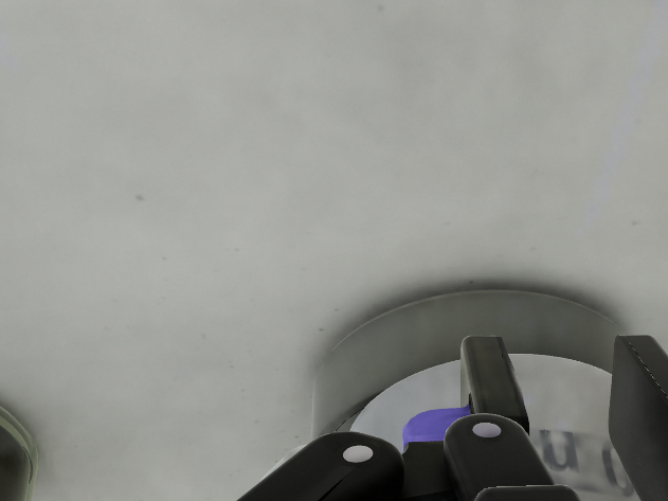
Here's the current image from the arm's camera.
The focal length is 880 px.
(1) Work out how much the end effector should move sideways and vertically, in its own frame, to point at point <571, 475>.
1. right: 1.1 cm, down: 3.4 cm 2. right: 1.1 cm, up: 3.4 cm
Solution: 1
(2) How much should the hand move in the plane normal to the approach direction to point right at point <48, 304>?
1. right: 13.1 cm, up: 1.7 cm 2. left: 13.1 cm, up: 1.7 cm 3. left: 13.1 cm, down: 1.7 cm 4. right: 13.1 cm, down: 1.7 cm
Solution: 3
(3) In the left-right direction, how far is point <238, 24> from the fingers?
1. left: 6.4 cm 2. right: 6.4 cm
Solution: 1
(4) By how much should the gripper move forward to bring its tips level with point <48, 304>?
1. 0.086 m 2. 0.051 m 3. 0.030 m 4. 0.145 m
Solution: 1
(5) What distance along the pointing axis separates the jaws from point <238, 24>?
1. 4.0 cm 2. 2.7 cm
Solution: 1
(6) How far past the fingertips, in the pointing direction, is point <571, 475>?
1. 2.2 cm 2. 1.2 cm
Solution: 1
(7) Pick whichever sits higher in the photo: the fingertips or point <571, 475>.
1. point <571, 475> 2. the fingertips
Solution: 2
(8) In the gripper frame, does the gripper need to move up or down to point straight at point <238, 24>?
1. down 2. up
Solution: 2
